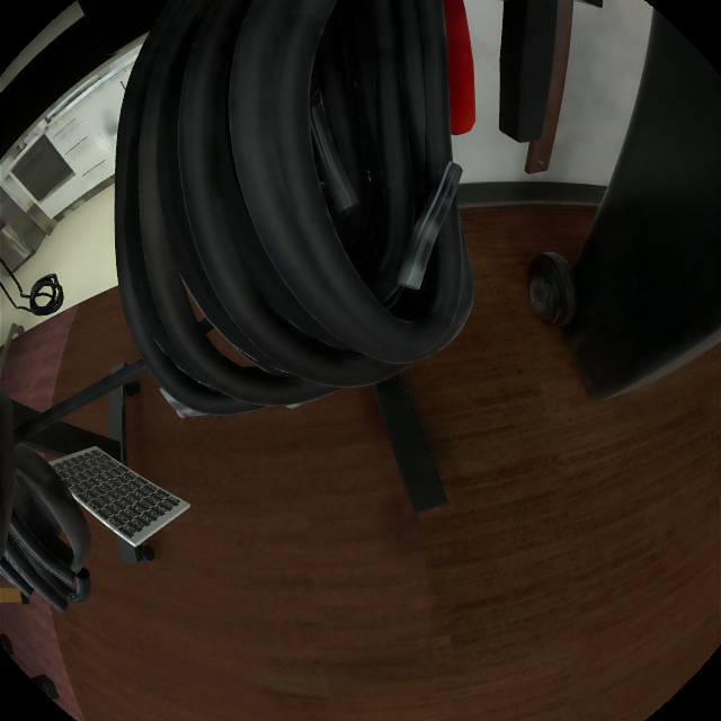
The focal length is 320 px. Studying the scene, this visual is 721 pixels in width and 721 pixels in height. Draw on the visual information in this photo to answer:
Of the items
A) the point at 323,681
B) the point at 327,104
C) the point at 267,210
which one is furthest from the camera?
the point at 323,681

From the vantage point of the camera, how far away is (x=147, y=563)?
634 millimetres

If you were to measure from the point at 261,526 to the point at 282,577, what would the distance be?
13.4 centimetres

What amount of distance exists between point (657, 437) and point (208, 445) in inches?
48.50

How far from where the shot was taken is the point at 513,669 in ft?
1.387

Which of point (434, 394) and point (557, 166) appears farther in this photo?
point (557, 166)

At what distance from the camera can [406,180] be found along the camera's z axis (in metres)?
0.072

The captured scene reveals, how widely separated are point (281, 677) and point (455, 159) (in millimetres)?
1526

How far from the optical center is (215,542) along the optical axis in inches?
25.64

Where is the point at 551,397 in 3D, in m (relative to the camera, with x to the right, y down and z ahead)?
(0.473, 0.091, 0.682)

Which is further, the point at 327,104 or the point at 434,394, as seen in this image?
the point at 434,394

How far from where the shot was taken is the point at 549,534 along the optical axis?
555 millimetres

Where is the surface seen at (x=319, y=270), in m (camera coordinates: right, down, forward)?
(-0.008, -0.017, 0.057)

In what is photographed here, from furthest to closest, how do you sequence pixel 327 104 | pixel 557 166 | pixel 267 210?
pixel 557 166, pixel 327 104, pixel 267 210

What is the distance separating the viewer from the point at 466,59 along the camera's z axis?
8.4 centimetres

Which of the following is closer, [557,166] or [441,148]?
[441,148]

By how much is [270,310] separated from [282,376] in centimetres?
2.5

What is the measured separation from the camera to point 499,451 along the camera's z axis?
0.655m

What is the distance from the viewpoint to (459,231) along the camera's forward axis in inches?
2.94

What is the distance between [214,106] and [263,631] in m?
0.893

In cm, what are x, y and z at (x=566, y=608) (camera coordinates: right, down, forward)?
(48.3, 58.4, 46.6)

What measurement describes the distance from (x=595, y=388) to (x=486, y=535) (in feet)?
1.422

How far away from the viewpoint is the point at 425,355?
76 mm
